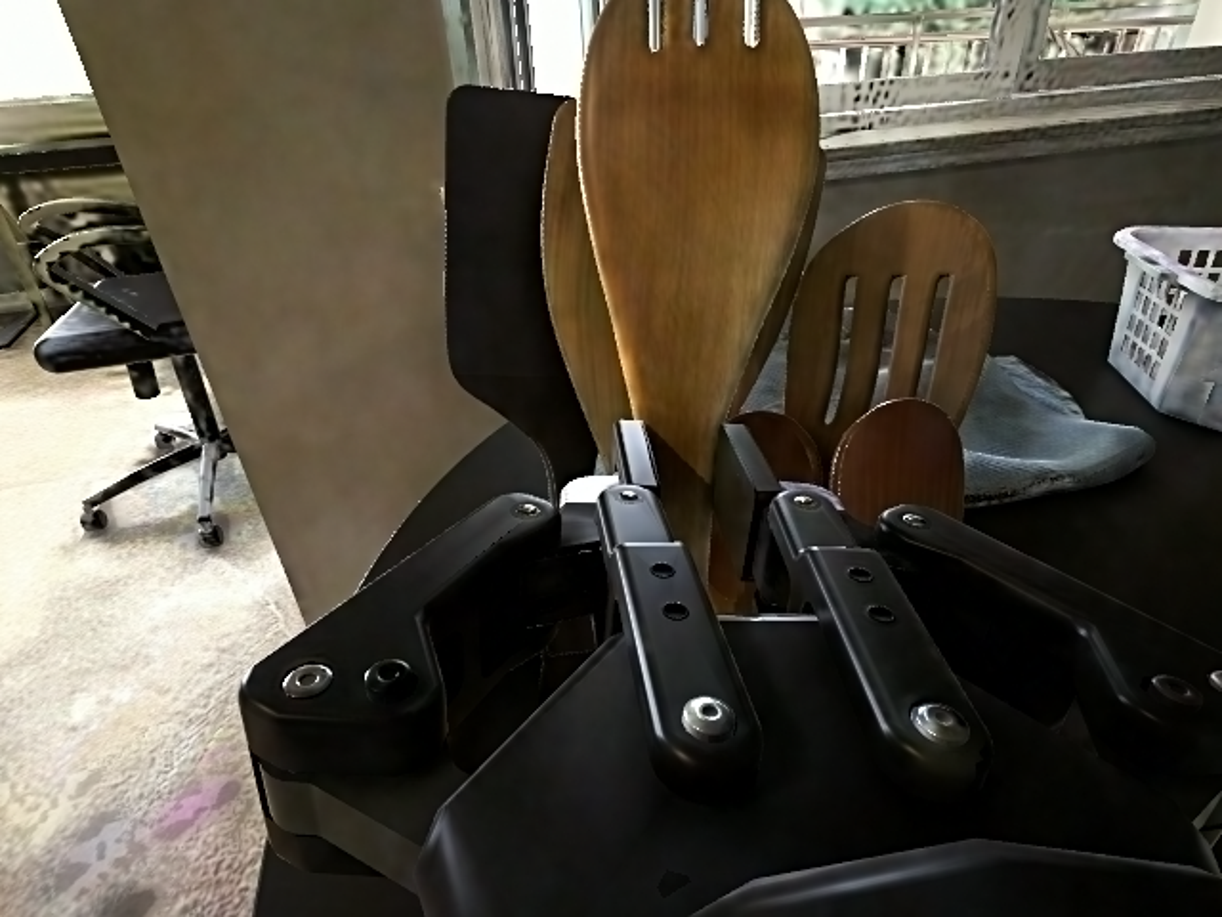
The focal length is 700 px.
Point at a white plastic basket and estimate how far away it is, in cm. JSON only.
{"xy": [1177, 377], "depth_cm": 55.7}
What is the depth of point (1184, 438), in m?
0.55
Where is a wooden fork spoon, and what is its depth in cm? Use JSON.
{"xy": [684, 312], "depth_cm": 16.5}
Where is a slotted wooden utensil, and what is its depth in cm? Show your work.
Pixel: (886, 241)
Edge pixels: (788, 338), (987, 354)
Size in the image = √((987 − 788)² + (354 − 338)²) = 200 px
Real size ≈ 5.8 cm
Depth = focal length × real size ÷ size in the image = 700 × 5.8 ÷ 200 = 20.3 cm
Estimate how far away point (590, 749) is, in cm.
7.8
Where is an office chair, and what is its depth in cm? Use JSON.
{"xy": [100, 325], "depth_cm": 149.3}
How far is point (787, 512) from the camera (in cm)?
12.5
